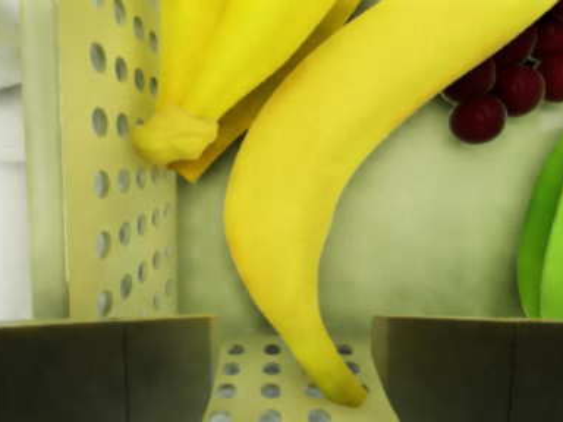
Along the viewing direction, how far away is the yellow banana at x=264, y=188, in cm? I'd estimate 12.4 cm.
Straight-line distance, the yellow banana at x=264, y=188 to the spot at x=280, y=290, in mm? 32 mm or so.
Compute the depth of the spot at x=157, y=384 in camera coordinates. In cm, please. Close to 5.9 cm.
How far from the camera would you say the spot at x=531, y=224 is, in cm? The depth is 16.1 cm.
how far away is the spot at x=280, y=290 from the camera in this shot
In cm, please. Somewhere near 12.4 cm.
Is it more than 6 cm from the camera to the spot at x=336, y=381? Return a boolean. True
